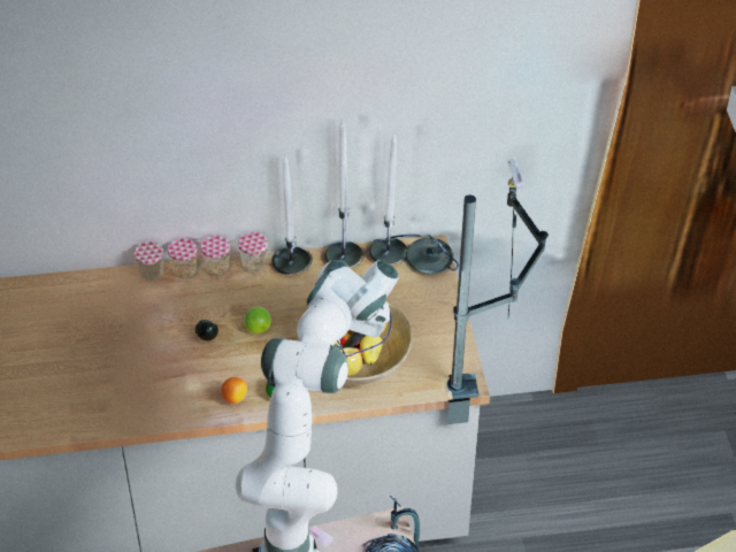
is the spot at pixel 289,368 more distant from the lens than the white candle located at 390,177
no
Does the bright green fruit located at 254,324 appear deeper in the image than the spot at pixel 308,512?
yes
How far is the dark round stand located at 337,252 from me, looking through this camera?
15.8 ft
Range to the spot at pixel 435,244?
15.8 ft
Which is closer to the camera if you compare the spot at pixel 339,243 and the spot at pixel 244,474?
the spot at pixel 244,474
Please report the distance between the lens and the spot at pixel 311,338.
12.7 ft
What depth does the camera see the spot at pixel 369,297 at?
13.7 ft
